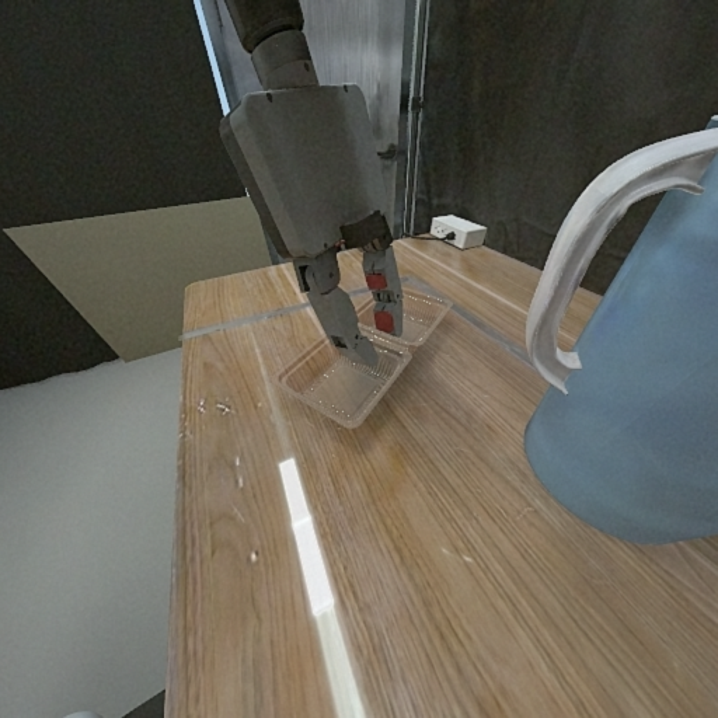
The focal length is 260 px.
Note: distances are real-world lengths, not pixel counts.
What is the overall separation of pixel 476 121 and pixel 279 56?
616 millimetres

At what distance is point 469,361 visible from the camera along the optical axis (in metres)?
0.378

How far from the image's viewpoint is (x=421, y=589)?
199mm

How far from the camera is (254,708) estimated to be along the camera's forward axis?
0.531 ft

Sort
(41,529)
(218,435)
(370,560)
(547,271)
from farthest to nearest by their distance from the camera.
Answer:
(41,529) > (218,435) > (370,560) > (547,271)

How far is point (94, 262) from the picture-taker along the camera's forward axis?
1.332 metres

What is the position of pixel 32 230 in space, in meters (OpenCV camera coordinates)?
(-1.482, -0.583, 1.173)

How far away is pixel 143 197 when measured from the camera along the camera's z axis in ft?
4.217

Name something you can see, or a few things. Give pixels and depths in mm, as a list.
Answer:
- white power outlet box [469,234]: 647 mm

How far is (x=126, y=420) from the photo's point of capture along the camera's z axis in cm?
137.2

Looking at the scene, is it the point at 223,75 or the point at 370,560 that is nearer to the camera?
the point at 370,560

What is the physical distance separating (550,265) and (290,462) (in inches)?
11.01

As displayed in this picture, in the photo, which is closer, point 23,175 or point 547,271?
point 547,271

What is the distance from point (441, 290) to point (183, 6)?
158.4 centimetres

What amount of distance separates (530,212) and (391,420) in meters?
0.574

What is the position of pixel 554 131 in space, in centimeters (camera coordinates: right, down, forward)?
(36.1, -42.1, 47.7)

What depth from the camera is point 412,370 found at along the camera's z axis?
1.206 ft

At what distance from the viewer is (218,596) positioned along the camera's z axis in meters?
0.200
